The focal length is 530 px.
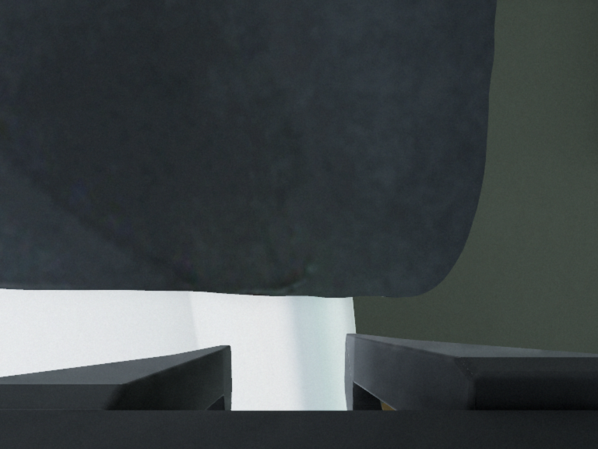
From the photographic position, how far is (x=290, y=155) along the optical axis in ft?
0.632

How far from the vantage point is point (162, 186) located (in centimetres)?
19.9

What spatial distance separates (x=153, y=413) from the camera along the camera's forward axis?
49 mm

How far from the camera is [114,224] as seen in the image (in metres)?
0.202

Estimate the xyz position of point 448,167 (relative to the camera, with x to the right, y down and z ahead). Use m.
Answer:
(0.055, -0.021, 0.197)

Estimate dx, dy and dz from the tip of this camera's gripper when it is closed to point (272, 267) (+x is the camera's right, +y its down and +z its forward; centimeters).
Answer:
(-0.7, -1.8, 7.2)

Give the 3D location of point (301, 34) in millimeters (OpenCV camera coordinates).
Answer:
(1, -66, 184)

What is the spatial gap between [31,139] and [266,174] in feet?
0.292

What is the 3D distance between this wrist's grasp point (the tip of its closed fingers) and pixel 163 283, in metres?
0.094

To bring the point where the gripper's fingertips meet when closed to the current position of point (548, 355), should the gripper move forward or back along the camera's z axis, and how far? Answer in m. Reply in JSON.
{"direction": "back", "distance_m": 0.072}

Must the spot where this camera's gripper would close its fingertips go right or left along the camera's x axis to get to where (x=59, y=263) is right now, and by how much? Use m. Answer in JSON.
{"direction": "left", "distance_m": 0.091}

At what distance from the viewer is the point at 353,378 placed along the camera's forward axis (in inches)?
4.39

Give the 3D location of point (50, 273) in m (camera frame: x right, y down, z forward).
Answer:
(-0.098, 0.019, 0.205)

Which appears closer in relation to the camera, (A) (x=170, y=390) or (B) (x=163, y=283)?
(A) (x=170, y=390)

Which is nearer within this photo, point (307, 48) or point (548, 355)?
point (548, 355)

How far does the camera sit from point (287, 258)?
0.200 metres

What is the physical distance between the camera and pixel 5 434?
0.047 metres

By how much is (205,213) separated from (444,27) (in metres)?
0.109

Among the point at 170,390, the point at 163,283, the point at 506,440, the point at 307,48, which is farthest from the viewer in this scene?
the point at 163,283

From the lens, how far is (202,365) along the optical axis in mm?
90

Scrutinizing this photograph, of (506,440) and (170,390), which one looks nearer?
(506,440)

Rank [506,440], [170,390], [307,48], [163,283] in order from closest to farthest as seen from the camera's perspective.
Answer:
[506,440], [170,390], [307,48], [163,283]

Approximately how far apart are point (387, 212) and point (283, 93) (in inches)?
2.29

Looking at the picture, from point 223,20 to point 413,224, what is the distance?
10.1 centimetres

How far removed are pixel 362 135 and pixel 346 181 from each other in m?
0.018

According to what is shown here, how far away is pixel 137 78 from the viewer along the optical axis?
0.628ft

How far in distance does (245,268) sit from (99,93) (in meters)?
0.084
